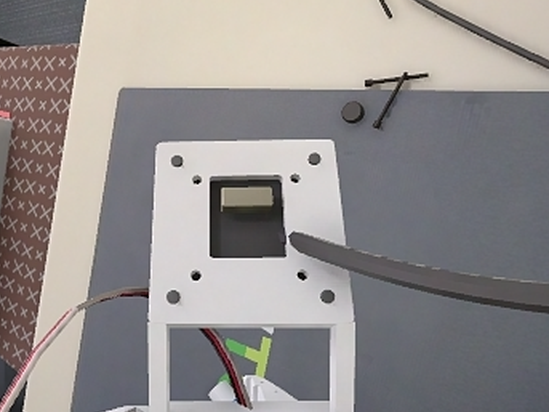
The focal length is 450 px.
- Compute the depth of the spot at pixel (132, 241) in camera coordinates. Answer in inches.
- That's 17.1 in.
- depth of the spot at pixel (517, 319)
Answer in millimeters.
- The depth is 295 mm.
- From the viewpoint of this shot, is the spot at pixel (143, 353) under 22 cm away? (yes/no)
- No.
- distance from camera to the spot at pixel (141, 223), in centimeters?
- Maybe 42.9 cm.
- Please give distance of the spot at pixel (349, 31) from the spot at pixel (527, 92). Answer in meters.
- Estimated: 0.126 m.
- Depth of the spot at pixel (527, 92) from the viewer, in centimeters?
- About 30.2 cm from the camera.
